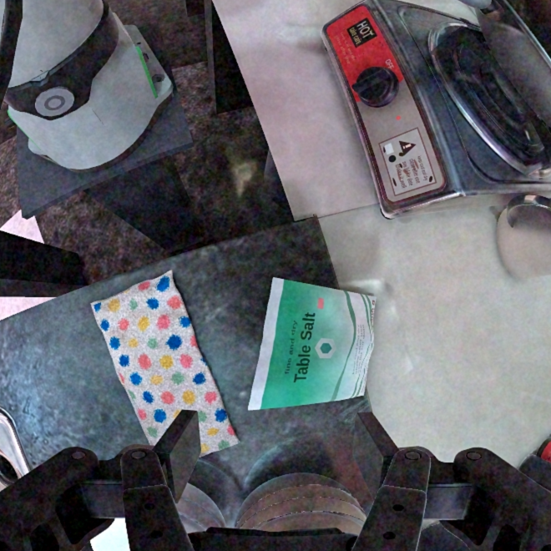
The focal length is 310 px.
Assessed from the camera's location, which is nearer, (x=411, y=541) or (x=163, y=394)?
(x=411, y=541)

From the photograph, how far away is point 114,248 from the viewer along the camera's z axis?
1045 millimetres

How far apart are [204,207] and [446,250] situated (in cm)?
90.8

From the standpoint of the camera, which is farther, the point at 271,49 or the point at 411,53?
the point at 271,49

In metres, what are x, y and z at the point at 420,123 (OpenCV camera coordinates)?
(0.149, -0.160, 0.271)

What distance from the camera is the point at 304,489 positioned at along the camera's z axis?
24.6 centimetres

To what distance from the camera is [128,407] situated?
294 millimetres

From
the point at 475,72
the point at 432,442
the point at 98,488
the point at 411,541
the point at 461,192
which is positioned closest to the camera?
the point at 411,541

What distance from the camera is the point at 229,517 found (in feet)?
0.975

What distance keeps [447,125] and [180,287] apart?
32.7 cm

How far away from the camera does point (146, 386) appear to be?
0.293m

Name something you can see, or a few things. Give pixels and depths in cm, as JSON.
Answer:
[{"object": "polka dot cloth", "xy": [140, 342], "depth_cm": 29.4}, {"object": "brownish-grey bowl", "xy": [248, 514], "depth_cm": 23.5}]

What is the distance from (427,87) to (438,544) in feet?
1.960

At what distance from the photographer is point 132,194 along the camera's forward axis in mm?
487

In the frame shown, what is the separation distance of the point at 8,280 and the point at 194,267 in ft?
2.041

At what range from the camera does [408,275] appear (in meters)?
0.351

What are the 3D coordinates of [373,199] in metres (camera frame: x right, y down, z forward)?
(0.117, -0.091, 0.352)

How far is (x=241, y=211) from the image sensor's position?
1.116 metres
